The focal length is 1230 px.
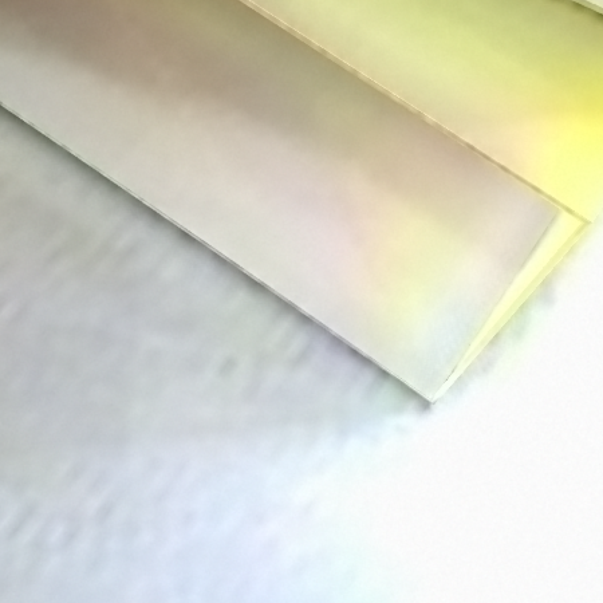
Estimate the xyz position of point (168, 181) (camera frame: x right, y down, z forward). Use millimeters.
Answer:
(-18, -16, 165)

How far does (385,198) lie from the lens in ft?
0.562

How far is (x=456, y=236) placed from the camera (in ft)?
0.559

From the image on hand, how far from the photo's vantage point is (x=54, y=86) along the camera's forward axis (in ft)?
0.558

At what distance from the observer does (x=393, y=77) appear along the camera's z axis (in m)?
0.124

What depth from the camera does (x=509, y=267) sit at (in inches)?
6.68

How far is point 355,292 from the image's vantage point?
6.39 inches

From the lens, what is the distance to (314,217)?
16.7cm

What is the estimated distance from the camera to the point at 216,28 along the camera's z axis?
18.1cm

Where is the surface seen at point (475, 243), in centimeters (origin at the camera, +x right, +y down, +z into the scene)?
(2.4, -0.8, 17.1)

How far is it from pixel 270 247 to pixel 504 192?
3.7 centimetres

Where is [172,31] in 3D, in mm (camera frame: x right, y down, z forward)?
(-19, -39, 179)

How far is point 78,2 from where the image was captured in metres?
0.179
